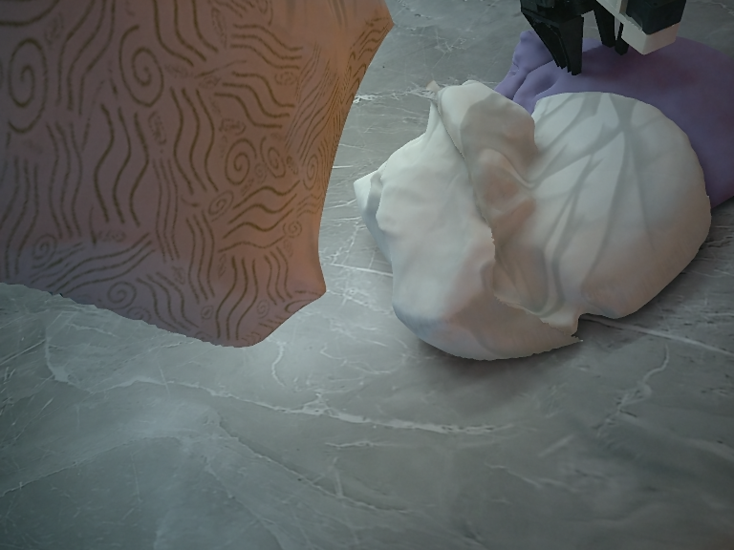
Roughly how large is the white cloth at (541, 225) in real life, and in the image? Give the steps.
Actual size: about 25.2 cm
Edge pixels: (359, 209), (704, 240)
Size in the image = sqrt((704 - 359)^2 + (240 - 209)^2) = 346 px
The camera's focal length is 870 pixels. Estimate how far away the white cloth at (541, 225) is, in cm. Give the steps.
Distance from the camera = focal length * actual size / size in the image = 870 * 25.2 / 346 = 63.4 cm
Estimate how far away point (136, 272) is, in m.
0.305
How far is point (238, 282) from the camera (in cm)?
34.6
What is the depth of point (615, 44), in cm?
75.6
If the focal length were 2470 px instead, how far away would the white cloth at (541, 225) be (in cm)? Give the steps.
Distance from the camera = focal length * actual size / size in the image = 2470 * 25.2 / 346 = 179.9 cm
